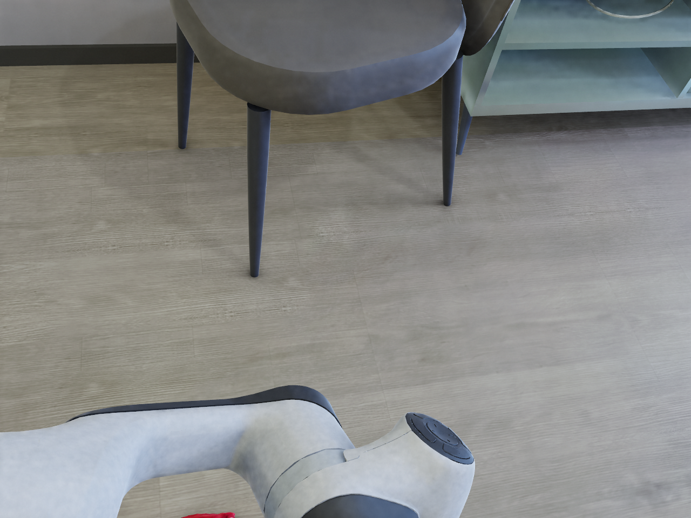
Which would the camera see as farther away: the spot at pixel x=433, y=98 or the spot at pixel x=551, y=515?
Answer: The spot at pixel x=433, y=98, it's more distant.
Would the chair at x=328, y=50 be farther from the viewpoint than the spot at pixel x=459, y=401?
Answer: no
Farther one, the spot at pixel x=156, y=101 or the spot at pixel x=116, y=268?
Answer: Looks like the spot at pixel x=156, y=101.
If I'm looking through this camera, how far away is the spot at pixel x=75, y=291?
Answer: 1.24 metres from the camera.
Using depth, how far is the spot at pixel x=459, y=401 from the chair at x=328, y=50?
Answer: About 0.66 metres, straight-line.
